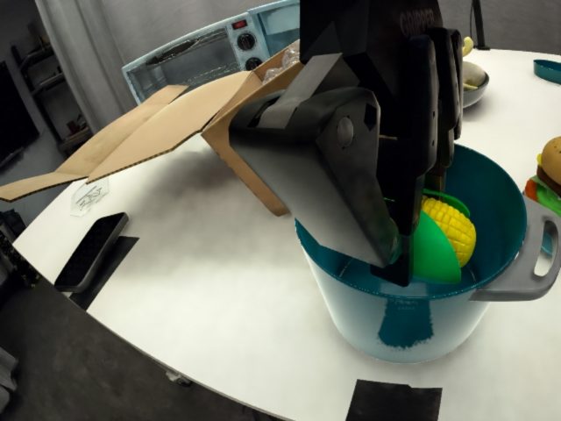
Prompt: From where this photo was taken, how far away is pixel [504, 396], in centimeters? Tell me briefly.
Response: That's 9.5 centimeters.

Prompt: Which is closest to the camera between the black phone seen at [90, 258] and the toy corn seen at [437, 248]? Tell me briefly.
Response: The toy corn, by the look of it.

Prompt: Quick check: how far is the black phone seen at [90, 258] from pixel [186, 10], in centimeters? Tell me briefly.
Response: Just about 146.1 centimeters.

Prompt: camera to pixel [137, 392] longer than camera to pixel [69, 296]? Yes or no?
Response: Yes

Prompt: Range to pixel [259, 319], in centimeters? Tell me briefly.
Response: It's about 18.9 centimeters away.

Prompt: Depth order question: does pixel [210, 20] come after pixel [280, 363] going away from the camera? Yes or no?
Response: Yes

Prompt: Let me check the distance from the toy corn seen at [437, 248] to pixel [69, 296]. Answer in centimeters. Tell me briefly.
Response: Just about 37.3 centimeters.

